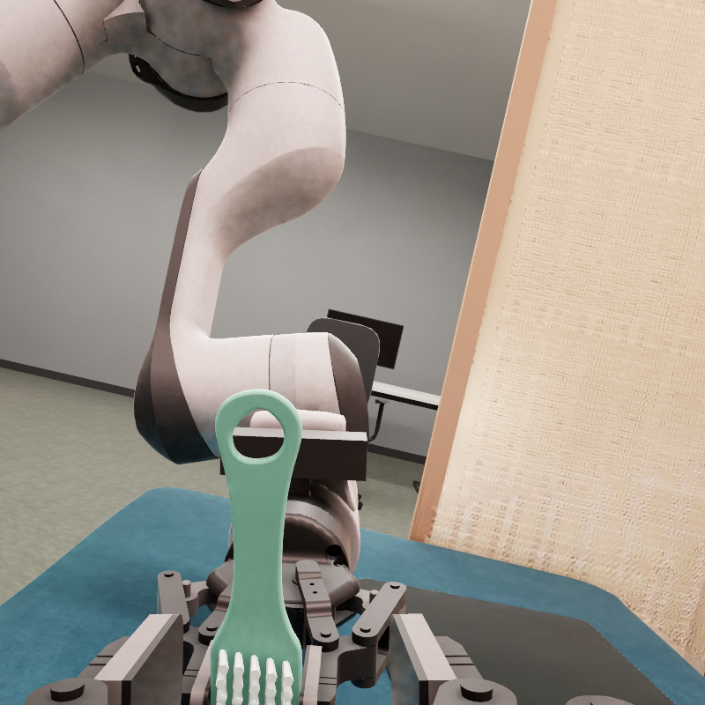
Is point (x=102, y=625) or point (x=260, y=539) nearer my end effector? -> point (x=260, y=539)
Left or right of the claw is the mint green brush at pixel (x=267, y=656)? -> left
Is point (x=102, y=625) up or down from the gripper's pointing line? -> down
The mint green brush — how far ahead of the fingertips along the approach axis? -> 0.100 metres
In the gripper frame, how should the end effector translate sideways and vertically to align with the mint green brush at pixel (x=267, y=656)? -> 0.013 metres to the left, 0.037 metres down
